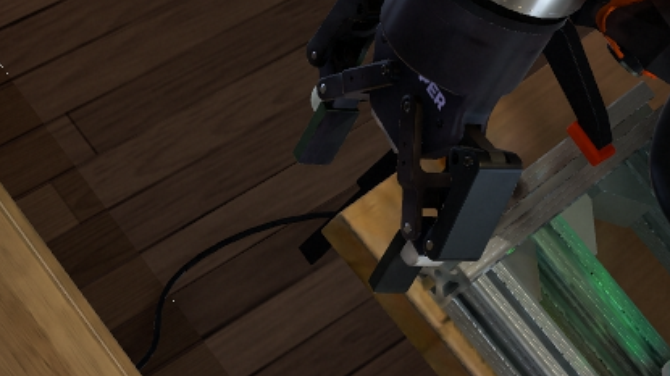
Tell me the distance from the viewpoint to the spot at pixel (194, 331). 2.74 m.
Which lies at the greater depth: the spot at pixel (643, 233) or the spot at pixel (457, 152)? The spot at pixel (643, 233).
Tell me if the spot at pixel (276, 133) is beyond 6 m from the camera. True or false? False.
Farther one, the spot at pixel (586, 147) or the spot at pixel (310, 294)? The spot at pixel (310, 294).
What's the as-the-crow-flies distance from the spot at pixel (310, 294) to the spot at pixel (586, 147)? 1.07 m.
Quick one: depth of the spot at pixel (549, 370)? 1.69 m.
